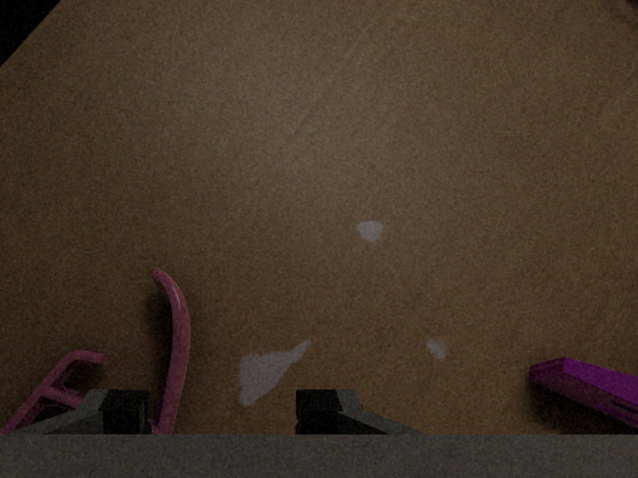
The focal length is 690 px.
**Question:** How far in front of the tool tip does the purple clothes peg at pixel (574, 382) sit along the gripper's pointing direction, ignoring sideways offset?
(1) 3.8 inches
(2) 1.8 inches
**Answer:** (1)

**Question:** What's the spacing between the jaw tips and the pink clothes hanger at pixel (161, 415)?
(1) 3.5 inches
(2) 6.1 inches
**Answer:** (1)

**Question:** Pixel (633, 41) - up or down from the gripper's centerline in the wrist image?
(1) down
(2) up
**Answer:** (2)

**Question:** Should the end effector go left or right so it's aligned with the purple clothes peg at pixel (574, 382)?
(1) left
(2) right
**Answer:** (2)

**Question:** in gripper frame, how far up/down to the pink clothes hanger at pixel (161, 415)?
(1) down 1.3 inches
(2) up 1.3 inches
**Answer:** (1)

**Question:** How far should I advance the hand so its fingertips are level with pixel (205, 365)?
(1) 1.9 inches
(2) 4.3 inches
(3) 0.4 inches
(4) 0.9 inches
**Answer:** (2)

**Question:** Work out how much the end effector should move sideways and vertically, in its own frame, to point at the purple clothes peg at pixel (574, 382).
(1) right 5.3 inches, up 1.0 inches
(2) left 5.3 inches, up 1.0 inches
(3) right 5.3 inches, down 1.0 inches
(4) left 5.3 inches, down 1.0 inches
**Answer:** (3)

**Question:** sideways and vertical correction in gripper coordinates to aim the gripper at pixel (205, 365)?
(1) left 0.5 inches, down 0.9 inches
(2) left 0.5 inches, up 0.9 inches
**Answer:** (1)

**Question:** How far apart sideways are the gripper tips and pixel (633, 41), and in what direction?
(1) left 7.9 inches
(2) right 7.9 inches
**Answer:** (2)

